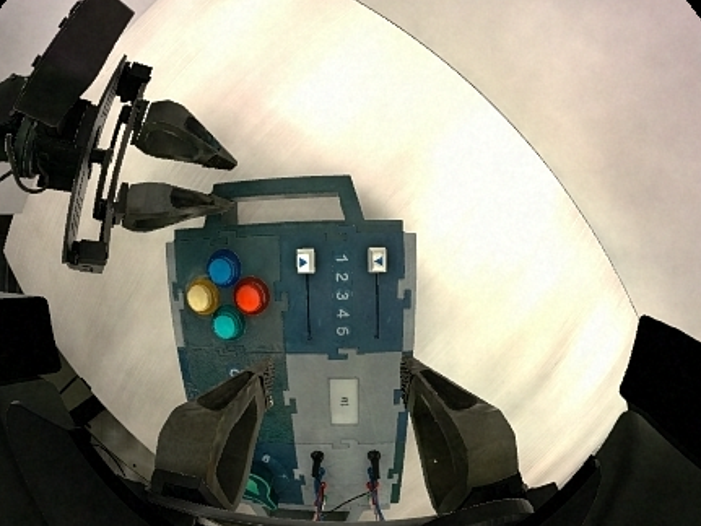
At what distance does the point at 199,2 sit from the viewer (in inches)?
11.53

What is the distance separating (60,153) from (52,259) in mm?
398

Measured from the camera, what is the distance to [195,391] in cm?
24.9

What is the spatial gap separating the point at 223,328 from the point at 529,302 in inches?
13.89

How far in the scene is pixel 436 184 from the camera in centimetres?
32.3

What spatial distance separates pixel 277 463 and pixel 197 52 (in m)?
0.515

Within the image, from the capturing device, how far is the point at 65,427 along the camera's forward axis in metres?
0.008

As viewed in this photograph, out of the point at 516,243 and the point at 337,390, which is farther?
the point at 516,243

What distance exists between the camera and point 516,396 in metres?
0.348

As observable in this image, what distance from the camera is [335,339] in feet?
0.808

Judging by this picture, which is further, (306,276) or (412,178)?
(412,178)

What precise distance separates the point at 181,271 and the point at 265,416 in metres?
0.156

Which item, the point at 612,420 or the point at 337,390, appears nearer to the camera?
the point at 337,390

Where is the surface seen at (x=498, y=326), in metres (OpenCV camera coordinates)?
(0.185, 0.078, 0.338)

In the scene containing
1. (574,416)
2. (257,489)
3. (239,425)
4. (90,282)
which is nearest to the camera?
(239,425)

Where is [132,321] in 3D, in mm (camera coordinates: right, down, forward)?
(-300, 79, 331)

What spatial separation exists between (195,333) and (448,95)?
0.380 m

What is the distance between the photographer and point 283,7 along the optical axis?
0.980 feet

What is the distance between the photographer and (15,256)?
1.044ft

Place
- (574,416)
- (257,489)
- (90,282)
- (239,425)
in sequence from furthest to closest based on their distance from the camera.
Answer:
(574,416) → (90,282) → (257,489) → (239,425)

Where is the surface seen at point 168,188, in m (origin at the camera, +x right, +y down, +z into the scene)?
(-0.110, -0.046, 0.155)

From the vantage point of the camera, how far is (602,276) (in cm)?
33.6

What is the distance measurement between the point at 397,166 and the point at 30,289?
2.173 ft
